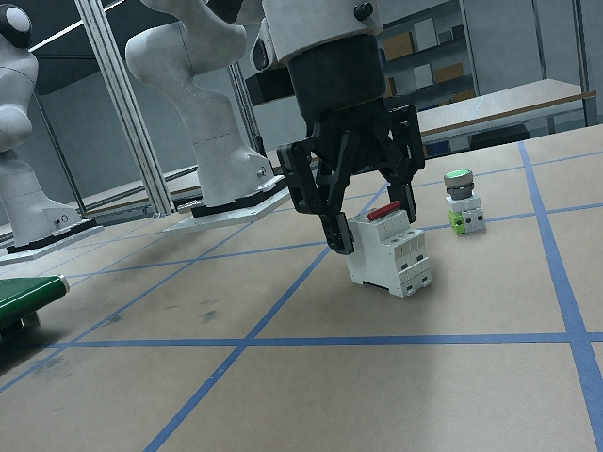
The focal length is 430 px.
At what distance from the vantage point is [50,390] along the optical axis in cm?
37.5

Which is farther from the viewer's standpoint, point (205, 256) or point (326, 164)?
point (205, 256)

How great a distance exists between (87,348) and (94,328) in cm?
5.8

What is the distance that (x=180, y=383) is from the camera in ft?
1.068

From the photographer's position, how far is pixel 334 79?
32.0 cm

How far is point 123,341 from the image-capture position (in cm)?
43.6

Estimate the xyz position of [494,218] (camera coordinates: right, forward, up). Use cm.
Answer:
(21.6, 48.1, 0.8)

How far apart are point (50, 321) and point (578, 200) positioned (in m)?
0.669

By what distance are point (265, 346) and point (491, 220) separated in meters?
0.294

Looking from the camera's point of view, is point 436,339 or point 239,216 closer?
point 436,339

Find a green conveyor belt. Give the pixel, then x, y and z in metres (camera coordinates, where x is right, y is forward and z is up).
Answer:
[1,312], at (-0.312, 0.439, -0.090)

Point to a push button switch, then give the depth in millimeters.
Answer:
(461, 190), 453 millimeters

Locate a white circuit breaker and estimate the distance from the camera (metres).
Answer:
(382, 265), 0.366 metres

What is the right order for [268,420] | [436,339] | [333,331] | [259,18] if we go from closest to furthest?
[268,420] → [436,339] → [333,331] → [259,18]

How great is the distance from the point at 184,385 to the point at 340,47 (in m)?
0.279

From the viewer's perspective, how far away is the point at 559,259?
1.148 feet

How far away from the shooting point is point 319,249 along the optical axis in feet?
1.811

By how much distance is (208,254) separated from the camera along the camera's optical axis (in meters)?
0.684

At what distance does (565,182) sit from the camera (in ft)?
1.761

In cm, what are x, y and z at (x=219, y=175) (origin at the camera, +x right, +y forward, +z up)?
(-17.8, 91.2, 10.9)
